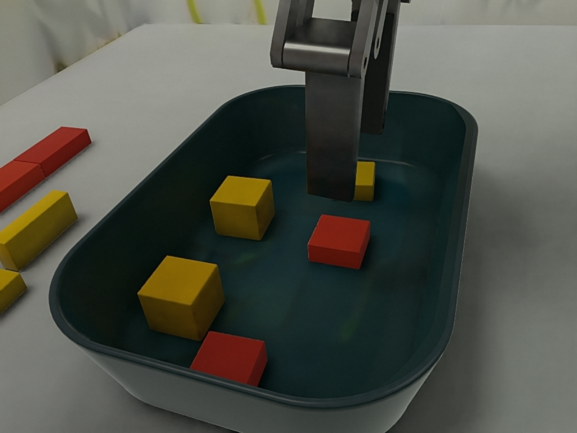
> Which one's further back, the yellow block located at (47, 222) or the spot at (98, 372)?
the yellow block located at (47, 222)
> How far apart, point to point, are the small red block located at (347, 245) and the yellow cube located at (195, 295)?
about 89 mm
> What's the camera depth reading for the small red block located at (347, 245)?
about 276 mm
